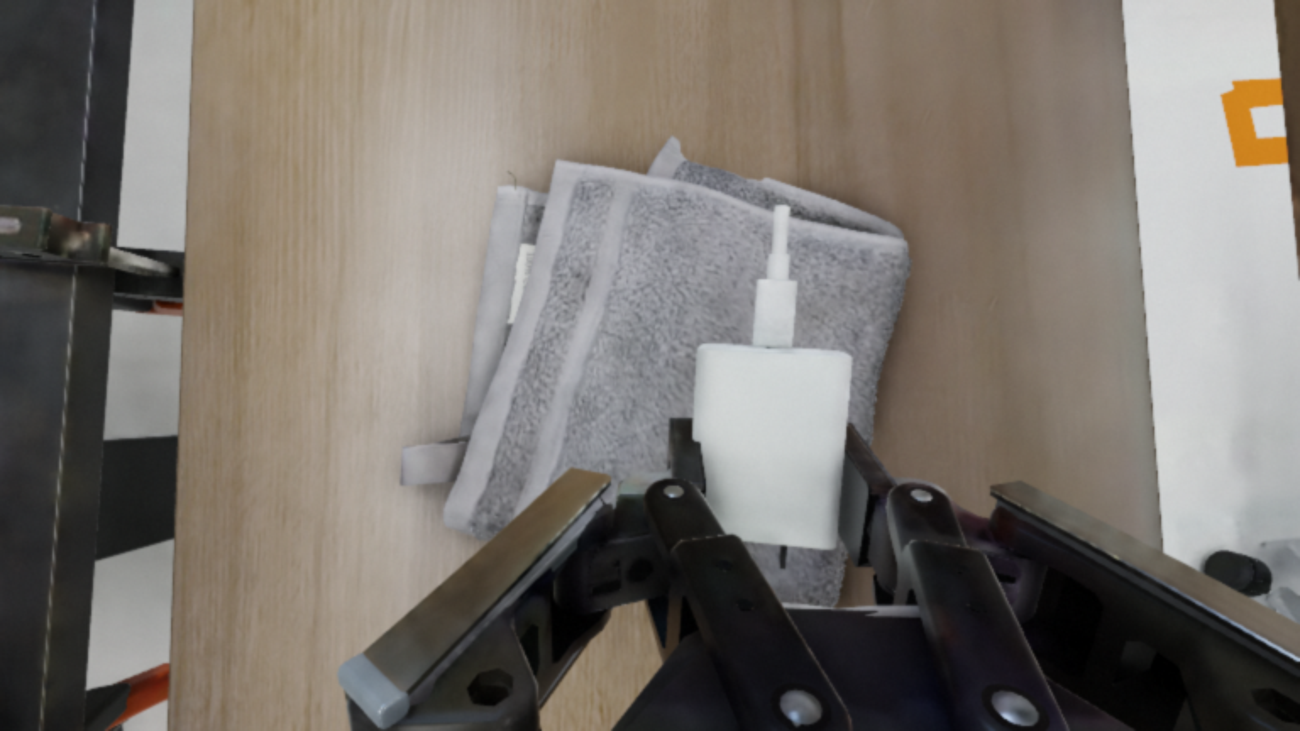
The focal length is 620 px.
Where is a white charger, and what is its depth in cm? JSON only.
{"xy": [747, 449], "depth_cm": 15.0}
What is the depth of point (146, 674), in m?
0.440
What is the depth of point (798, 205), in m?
0.290
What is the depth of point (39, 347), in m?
0.274
